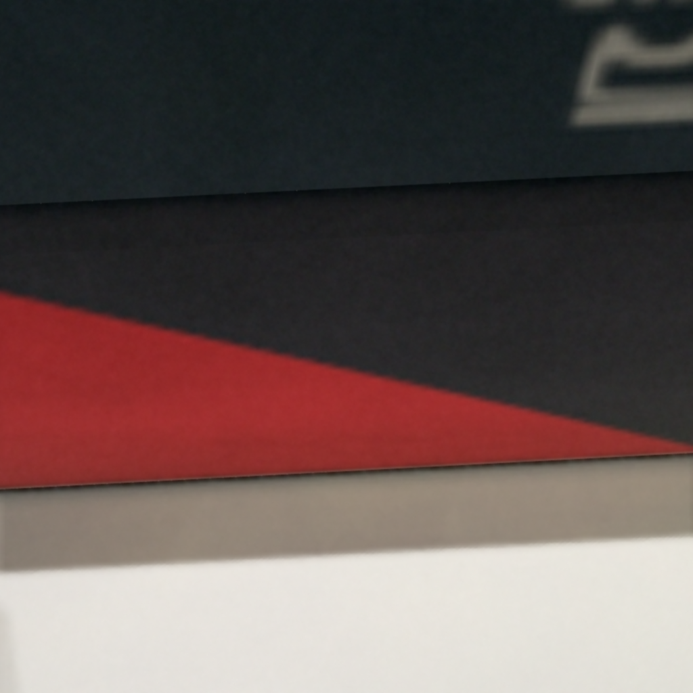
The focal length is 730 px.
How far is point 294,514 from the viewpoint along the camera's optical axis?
0.467 ft

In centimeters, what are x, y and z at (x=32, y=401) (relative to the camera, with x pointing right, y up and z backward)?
(-5.3, -0.9, -12.4)

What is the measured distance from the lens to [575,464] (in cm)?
14.7

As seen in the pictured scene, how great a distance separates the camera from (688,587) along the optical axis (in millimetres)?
131

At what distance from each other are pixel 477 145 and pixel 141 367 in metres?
0.065

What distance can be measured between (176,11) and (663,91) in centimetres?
5.2

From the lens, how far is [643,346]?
0.119 meters

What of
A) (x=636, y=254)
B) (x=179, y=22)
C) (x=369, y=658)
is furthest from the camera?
(x=369, y=658)

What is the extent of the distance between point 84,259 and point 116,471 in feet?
0.185

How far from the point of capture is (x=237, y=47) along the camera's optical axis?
0.242ft

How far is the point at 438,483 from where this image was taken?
14.6 cm

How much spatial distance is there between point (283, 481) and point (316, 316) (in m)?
0.049

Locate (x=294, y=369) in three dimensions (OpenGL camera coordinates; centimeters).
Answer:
(-0.9, -0.4, -12.0)

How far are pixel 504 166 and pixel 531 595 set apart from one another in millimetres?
81

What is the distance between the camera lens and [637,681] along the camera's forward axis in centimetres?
12.1

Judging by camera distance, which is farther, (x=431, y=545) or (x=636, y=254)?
(x=431, y=545)

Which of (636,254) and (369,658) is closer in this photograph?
(636,254)

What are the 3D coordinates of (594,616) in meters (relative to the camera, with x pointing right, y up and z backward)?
(0.044, -0.048, -0.128)

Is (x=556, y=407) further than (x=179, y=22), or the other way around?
(x=556, y=407)

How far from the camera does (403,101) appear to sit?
0.079 m

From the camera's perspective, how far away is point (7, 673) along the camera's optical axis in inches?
4.93

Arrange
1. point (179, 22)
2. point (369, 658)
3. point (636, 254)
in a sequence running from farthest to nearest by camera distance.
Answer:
point (369, 658), point (636, 254), point (179, 22)
